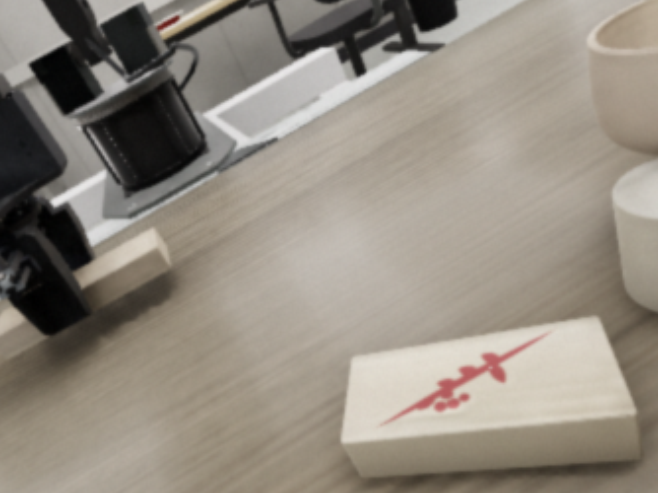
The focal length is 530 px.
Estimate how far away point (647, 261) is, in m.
0.128
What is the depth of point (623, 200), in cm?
12.8
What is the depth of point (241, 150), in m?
0.437
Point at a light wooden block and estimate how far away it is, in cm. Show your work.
Position in the image: (127, 277)
Endpoints: (83, 292), (165, 246)
Size in the image = sqrt((165 - 83)^2 + (292 - 246)^2) = 94 px
Actual size: about 4.5 cm
Distance = focal length * actual size / size in the image = 530 * 4.5 / 94 = 25.4 cm
